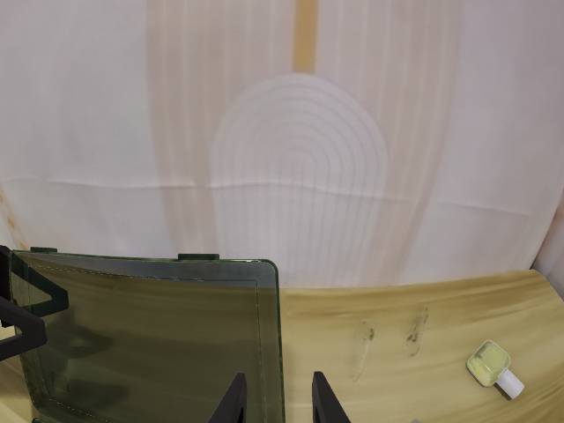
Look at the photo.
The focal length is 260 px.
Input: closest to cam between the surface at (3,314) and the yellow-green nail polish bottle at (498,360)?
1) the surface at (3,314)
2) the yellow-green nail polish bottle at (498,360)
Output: 1) the surface at (3,314)
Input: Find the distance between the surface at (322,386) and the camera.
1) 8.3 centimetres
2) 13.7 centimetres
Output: 1) 8.3 centimetres
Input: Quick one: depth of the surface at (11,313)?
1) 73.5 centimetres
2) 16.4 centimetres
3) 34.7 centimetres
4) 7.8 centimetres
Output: 4) 7.8 centimetres
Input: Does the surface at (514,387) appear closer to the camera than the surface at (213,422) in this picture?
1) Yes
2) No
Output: 2) No
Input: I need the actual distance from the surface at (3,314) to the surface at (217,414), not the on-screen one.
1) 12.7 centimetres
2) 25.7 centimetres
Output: 1) 12.7 centimetres
